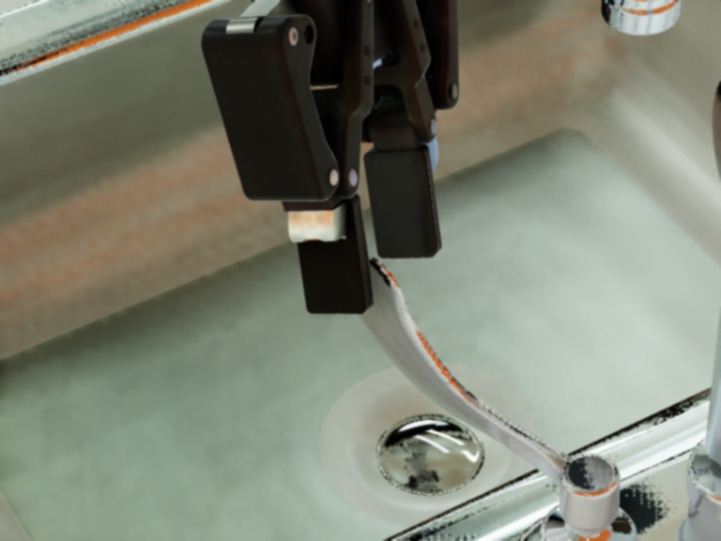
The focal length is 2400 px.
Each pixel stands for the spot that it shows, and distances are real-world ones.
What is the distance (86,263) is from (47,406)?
0.079 meters

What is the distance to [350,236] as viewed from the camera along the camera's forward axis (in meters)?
0.739

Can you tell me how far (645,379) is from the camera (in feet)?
3.322

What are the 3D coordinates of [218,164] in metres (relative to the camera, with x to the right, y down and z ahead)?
(-0.064, -0.048, 1.085)

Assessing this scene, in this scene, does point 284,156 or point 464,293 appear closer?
point 284,156

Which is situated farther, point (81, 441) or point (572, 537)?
point (81, 441)

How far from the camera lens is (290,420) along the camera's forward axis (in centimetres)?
100.4

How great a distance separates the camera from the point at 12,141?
3.357ft

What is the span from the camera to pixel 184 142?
3.523 ft

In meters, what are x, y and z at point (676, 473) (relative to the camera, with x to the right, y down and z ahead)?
(0.104, 0.067, 0.789)

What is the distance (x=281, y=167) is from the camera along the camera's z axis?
0.708m

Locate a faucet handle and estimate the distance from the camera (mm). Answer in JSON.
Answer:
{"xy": [590, 512], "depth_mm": 736}

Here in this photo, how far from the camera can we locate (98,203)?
1.064m

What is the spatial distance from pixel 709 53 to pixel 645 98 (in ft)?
0.169

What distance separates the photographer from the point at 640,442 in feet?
2.735

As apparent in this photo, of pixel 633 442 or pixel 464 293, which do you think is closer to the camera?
pixel 633 442

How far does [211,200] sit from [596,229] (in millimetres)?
174

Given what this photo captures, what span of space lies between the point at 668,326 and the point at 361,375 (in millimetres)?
135
